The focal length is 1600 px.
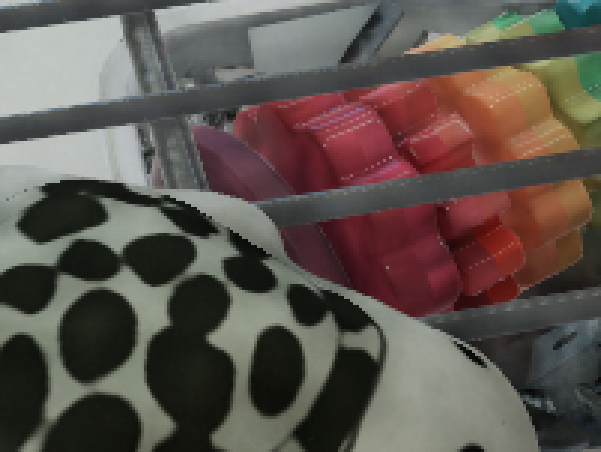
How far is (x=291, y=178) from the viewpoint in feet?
2.294

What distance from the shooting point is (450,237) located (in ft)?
2.241

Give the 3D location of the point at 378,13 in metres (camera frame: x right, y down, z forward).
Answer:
(0.040, -0.110, 0.837)

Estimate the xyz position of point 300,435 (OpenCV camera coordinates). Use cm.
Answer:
(0.0, 1.8, 13.9)

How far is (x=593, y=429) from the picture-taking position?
2.419ft

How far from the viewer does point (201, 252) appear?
149mm

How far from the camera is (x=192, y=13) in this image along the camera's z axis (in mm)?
865

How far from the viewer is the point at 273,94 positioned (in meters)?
0.197

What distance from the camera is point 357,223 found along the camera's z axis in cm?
66.1

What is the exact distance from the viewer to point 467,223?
679 mm

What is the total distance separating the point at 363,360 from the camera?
144mm
